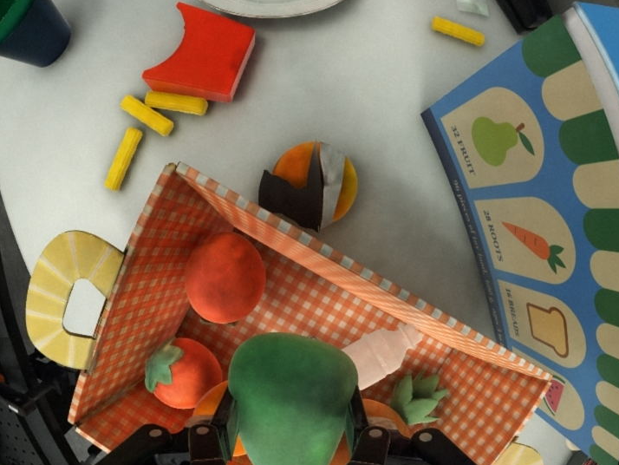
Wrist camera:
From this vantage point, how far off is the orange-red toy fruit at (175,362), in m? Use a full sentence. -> Measured from the camera, the orange-red toy fruit at (175,362) is 0.179 m away.
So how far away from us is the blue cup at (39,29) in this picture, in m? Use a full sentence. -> The blue cup at (39,29) sits 0.164 m from the camera.
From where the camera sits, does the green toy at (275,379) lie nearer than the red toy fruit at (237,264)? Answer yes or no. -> yes
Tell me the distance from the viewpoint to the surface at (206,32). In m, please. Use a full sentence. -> The surface at (206,32) sits 0.198 m from the camera.
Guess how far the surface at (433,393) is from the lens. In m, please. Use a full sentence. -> The surface at (433,393) is at a depth of 0.209 m.
